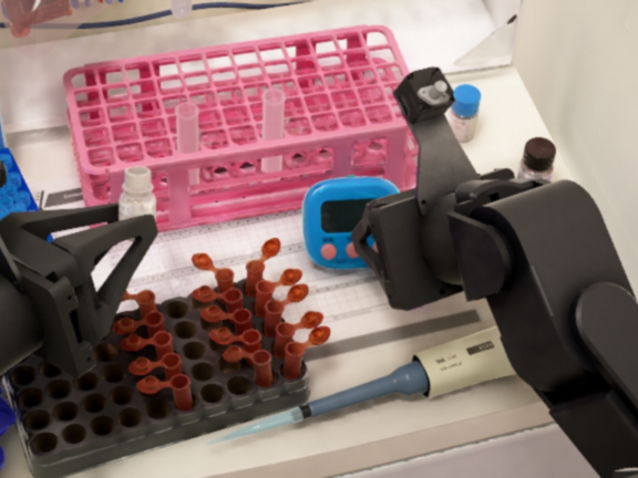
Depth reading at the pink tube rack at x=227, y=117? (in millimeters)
Around 1142mm.

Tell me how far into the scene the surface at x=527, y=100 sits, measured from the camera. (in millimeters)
Around 1179mm.

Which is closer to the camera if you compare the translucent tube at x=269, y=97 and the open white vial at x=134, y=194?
The open white vial.

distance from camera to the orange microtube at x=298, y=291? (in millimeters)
Around 982mm.

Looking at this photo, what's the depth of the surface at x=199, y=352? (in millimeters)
Around 987mm.

